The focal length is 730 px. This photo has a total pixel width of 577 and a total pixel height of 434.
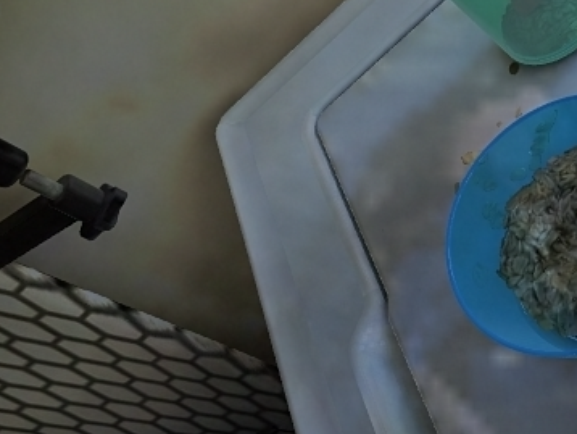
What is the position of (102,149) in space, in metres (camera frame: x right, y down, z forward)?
(-0.165, -0.063, 0.696)

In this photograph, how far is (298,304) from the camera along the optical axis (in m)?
0.467

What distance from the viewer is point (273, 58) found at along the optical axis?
0.669 meters

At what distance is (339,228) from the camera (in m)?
0.471

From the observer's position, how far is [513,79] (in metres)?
0.410

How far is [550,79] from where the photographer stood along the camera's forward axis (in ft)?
1.278

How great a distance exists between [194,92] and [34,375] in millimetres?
304

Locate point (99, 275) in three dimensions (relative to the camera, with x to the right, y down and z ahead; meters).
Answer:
(-0.189, 0.057, 0.800)

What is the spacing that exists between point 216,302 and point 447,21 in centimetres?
49.0

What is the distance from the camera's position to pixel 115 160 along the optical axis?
708 millimetres

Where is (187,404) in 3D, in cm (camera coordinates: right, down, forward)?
(-10.1, 19.4, 81.7)

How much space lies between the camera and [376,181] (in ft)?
1.515

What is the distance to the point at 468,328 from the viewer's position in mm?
366

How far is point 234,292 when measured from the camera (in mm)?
868

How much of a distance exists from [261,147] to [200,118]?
0.476 ft
